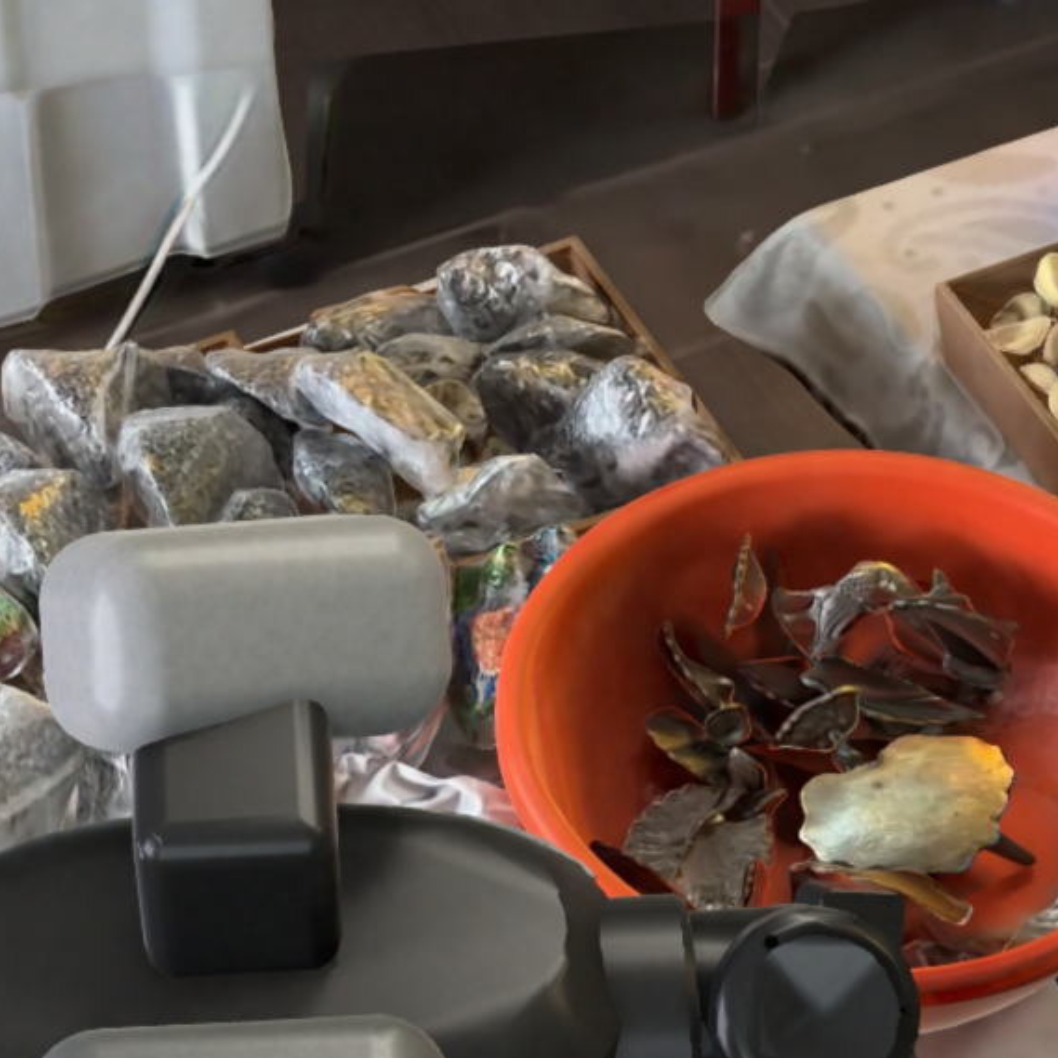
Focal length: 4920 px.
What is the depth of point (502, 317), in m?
3.01
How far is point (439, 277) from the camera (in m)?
3.01
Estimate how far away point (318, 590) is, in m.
1.96
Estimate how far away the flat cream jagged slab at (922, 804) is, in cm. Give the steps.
True size ≈ 11.7 cm
Opposite edges: (801, 799), (1007, 808)
Apparent size = √((1007 - 801)² + (808 - 799)²) = 206 px
Distance = focal length · true size / apparent size = 4920 · 11.7 / 206 = 279.4 cm
